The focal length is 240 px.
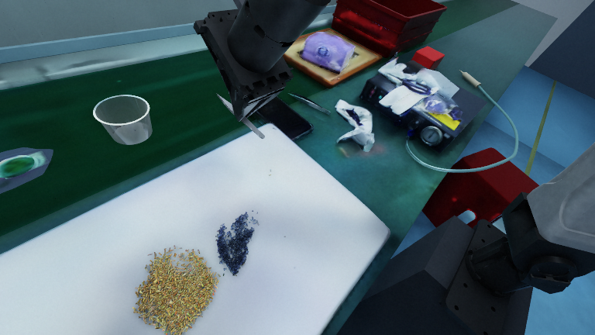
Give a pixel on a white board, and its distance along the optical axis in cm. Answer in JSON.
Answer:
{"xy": [326, 225], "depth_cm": 34.0}

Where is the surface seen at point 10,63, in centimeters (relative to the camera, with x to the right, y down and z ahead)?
(-52.7, -19.0, 43.6)

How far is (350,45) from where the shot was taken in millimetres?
766

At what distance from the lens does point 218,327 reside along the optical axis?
0.242 metres

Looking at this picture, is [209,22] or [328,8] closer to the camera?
[209,22]

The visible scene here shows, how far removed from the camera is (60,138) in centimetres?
36.7

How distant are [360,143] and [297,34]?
317mm

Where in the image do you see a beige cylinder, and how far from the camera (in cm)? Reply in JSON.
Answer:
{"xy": [472, 81], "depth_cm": 80.1}

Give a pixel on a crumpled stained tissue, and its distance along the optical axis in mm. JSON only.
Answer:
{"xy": [349, 113], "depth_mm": 549}

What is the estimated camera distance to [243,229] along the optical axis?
0.312 metres

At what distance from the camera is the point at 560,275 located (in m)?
0.256

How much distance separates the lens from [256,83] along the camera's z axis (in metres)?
0.269

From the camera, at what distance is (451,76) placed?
82.5 centimetres

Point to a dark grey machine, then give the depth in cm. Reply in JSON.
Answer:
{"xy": [438, 130], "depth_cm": 49.8}

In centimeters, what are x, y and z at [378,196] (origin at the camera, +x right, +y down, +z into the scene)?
(14.3, 5.1, 41.9)

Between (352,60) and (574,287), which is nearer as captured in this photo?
(352,60)

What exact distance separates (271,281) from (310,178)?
0.546 feet

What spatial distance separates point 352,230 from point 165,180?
0.276 m

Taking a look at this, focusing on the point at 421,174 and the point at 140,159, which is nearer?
the point at 140,159

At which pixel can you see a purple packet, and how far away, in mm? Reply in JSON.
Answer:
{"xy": [321, 55], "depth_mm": 648}

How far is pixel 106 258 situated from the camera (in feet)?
0.856

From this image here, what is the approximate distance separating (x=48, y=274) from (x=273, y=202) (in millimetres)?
248
